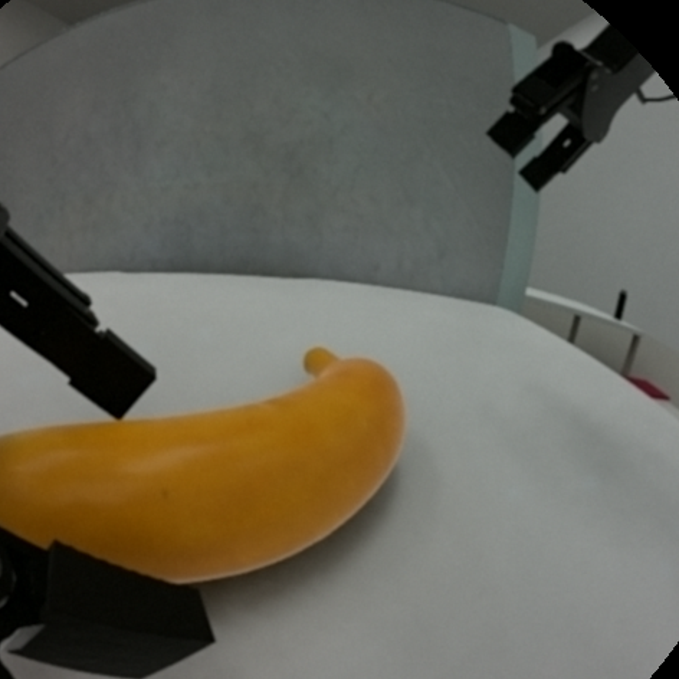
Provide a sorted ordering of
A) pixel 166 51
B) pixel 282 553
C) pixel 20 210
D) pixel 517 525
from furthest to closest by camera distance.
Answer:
pixel 20 210 > pixel 166 51 > pixel 517 525 > pixel 282 553

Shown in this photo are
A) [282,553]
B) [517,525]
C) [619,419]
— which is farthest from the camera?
[619,419]

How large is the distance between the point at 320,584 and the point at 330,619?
11 millimetres

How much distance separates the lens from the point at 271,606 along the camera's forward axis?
57 mm

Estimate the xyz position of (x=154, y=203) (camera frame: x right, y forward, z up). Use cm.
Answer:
(-33.9, 50.7, 27.0)

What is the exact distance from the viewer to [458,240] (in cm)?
56.6

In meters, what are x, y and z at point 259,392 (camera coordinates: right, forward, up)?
(-0.040, 0.159, -0.027)

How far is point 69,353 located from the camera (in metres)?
0.062

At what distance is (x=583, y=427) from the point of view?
0.165m

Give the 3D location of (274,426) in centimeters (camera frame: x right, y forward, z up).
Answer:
(-1.3, 6.4, -1.8)

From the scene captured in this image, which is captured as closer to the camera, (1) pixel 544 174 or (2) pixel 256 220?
(1) pixel 544 174

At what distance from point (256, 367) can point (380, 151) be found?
0.493 meters

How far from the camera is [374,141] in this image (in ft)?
1.647

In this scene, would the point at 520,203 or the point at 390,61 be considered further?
the point at 520,203

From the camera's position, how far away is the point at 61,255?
0.512 m

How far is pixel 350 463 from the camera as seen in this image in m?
0.069

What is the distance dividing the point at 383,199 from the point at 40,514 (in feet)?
1.942

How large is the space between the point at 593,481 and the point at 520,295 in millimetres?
572

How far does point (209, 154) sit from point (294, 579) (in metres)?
0.622

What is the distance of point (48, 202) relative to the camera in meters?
0.467

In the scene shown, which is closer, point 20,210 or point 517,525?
point 517,525

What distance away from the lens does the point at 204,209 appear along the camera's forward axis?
0.521 meters
